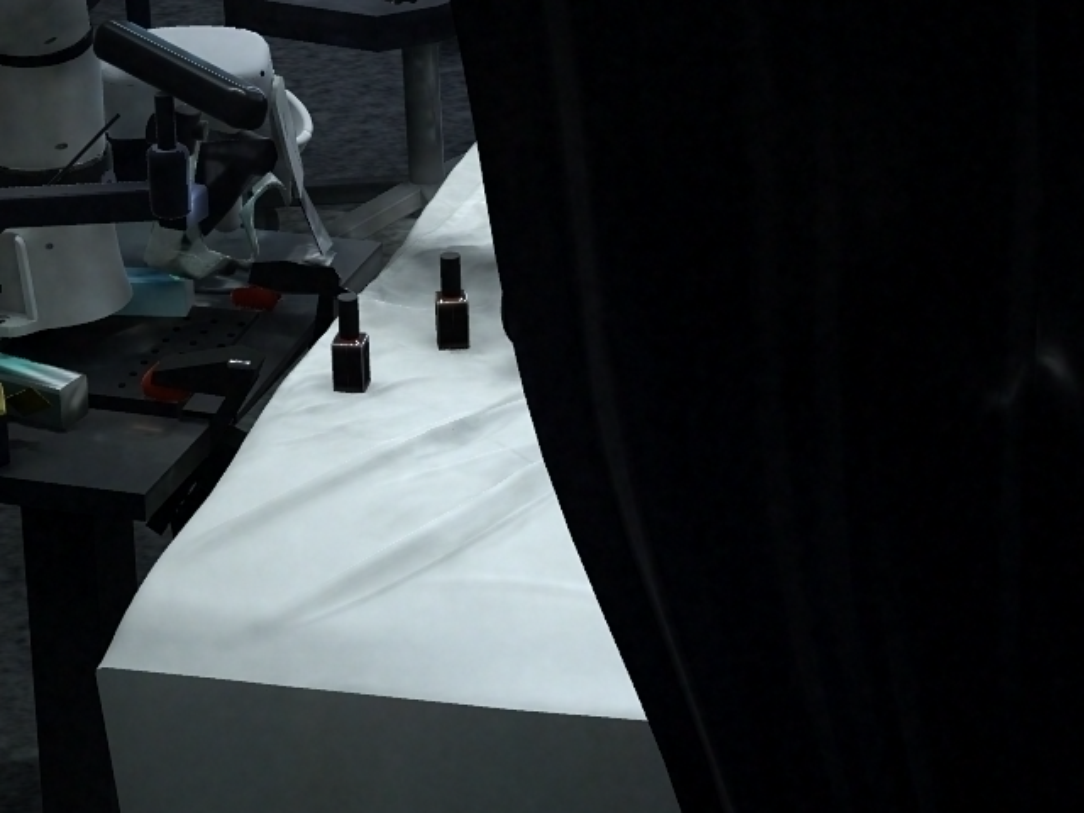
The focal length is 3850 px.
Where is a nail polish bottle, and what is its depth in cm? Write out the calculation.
Pixel: (351, 358)
Opposite edges: (349, 340), (352, 392)
Size in pixels = √((352 − 349)² + (392 − 340)²) = 52 px
Actual size ≈ 4.5 cm
Distance from the camera = focal length × actual size / size in pixels = 3850 × 4.5 / 52 = 333.2 cm
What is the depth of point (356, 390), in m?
3.13
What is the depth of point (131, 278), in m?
3.47
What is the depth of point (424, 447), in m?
3.03
